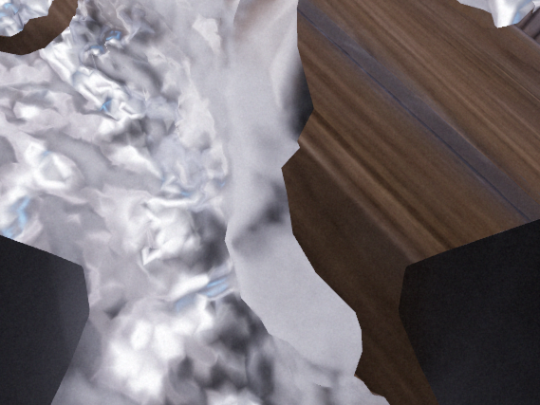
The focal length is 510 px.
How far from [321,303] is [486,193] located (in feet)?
0.606

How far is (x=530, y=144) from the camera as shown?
11.79 inches

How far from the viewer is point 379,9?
1.114ft

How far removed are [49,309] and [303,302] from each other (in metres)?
0.041

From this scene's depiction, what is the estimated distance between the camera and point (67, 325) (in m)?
0.090

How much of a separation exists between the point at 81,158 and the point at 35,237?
0.089 ft

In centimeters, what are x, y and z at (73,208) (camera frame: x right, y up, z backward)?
(-4.9, -0.1, -12.5)

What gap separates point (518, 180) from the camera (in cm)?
26.4

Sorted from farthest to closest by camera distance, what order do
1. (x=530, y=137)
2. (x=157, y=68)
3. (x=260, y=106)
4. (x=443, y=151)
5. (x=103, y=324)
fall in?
(x=530, y=137)
(x=443, y=151)
(x=157, y=68)
(x=103, y=324)
(x=260, y=106)

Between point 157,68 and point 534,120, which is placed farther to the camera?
point 534,120

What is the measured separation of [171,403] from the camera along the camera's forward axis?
109 mm

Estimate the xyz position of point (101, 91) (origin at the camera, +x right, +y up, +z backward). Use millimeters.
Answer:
(-51, 34, -151)

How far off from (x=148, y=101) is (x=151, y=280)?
2.11 inches

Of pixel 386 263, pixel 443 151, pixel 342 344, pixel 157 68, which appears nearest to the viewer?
pixel 342 344

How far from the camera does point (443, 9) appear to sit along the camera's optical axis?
39.7 centimetres

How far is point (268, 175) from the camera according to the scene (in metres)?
0.075

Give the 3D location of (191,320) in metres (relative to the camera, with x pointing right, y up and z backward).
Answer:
(-0.018, -0.027, -0.120)

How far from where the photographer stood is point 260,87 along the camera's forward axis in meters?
0.067

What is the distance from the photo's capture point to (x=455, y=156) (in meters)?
0.252

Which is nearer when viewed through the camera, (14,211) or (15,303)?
(15,303)

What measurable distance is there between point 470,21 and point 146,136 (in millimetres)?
346

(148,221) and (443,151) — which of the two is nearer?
(148,221)

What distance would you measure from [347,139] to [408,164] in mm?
30
